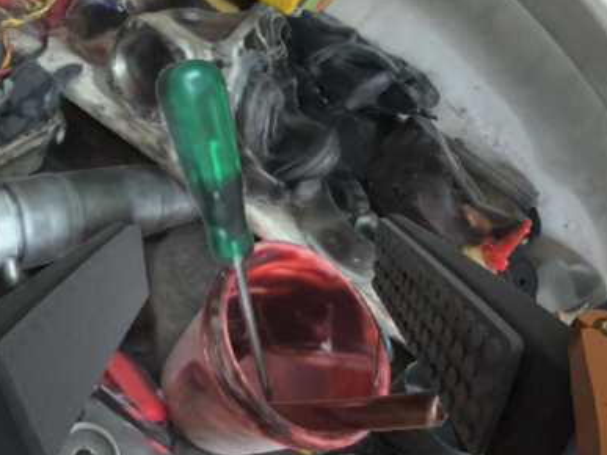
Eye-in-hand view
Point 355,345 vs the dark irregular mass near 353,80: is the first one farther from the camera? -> No.
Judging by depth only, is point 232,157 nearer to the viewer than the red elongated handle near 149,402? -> Yes.
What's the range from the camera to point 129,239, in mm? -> Looks like 88 millimetres.
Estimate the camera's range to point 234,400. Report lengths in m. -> Close to 0.153 metres.
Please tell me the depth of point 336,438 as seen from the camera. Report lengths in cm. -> Point 336,438 sits about 16.1 centimetres away.
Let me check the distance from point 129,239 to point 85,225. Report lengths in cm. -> Around 15.3 centimetres.
